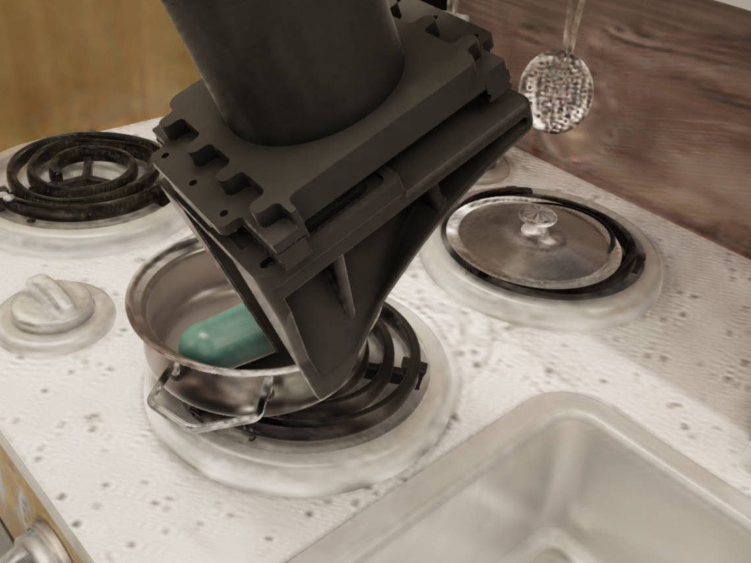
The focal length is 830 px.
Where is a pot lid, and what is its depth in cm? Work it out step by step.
Pixel: (555, 247)
Edge pixels: (446, 225), (621, 260)
Apparent span = √((621 - 446)² + (260 - 225)²) = 178 px
Physical span ≈ 9.4 cm
Depth = focal length × physical span / apparent span = 830 × 9.4 / 178 = 43.8 cm
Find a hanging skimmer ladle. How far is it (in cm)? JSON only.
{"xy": [562, 57], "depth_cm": 47.6}
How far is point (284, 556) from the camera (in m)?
0.290
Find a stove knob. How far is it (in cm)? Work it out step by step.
Pixel: (52, 306)
Edge pixels: (13, 298), (90, 317)
Apparent span = √((90 - 13)² + (317 - 298)²) = 79 px
Physical span ≈ 3.6 cm
Depth = focal length × physical span / apparent span = 830 × 3.6 / 79 = 37.8 cm
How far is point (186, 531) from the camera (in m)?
0.296
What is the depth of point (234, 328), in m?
0.326
